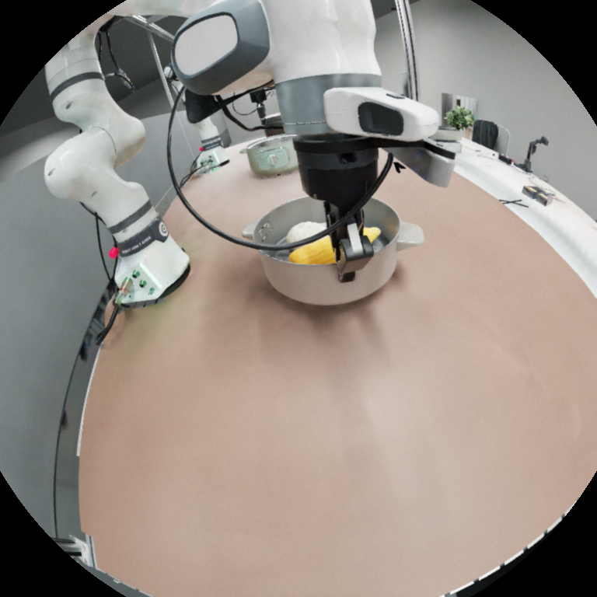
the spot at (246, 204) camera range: 0.723 metres
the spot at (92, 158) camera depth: 0.241 metres
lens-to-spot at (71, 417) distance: 0.554 metres
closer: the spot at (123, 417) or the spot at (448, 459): the spot at (448, 459)
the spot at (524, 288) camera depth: 0.320 metres
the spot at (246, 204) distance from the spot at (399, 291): 0.567 metres
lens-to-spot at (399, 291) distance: 0.381 metres
